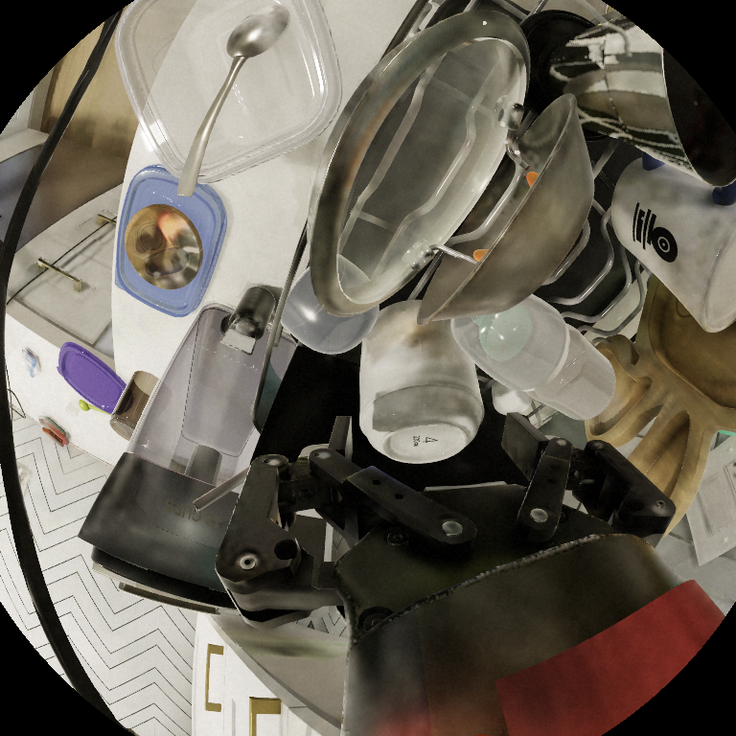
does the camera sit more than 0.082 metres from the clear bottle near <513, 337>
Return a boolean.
true

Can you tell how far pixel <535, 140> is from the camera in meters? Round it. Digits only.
0.11

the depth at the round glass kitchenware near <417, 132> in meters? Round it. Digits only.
0.06

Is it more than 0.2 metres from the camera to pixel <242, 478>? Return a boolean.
false

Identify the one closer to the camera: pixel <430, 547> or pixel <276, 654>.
pixel <430, 547>

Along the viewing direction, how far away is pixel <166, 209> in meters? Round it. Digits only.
0.19

